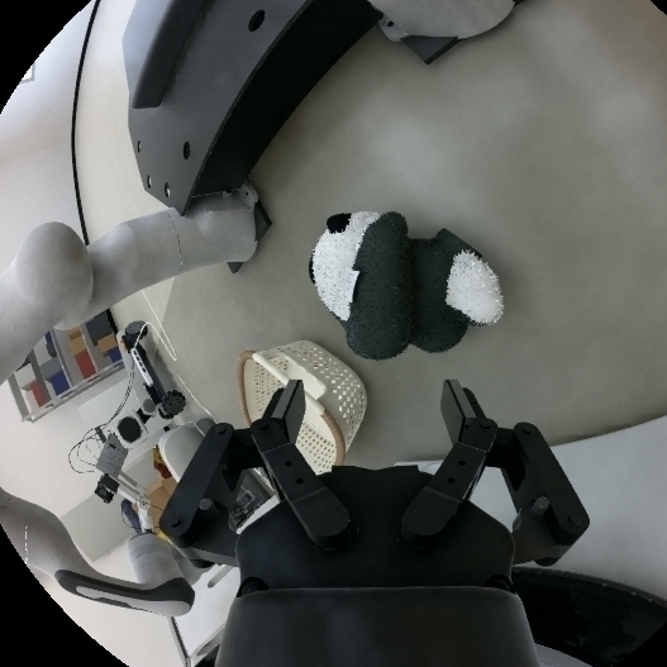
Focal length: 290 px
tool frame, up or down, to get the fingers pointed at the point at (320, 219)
up
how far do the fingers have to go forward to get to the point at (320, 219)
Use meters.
0.274
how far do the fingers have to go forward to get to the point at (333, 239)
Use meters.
0.123
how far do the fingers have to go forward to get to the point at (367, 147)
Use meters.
0.220
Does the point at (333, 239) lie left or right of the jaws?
left
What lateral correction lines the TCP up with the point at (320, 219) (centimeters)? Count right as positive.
-7.1
